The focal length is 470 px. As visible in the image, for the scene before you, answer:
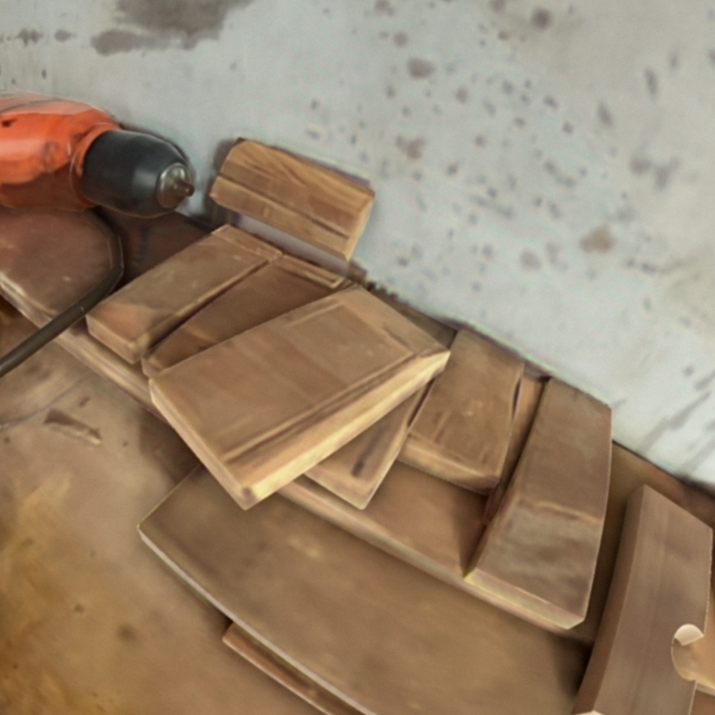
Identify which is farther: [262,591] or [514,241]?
[514,241]

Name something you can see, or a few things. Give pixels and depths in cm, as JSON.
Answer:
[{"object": "wood offcut", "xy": [319, 390], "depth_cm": 13.8}, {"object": "orange drill", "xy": [23, 143], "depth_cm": 18.0}]

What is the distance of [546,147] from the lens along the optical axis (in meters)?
0.144

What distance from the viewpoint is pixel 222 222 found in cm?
23.0

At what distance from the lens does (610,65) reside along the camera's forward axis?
117 millimetres

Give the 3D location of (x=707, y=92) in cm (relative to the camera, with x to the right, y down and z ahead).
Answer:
(11.5, -8.3, 10.6)

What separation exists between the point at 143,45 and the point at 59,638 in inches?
10.39

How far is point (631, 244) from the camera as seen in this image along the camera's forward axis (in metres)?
0.148

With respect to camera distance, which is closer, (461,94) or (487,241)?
(461,94)

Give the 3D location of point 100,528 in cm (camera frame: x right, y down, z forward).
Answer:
(-9.2, 6.3, 14.6)

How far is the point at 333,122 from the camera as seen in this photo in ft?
0.568

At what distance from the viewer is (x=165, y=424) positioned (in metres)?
0.186

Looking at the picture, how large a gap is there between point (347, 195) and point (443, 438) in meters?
0.102

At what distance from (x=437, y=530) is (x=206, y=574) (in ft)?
0.241

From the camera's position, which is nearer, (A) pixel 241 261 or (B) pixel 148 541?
(B) pixel 148 541

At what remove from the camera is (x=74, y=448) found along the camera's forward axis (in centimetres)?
16.5

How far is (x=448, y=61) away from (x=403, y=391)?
11.6 centimetres

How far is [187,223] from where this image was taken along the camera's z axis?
0.764 ft
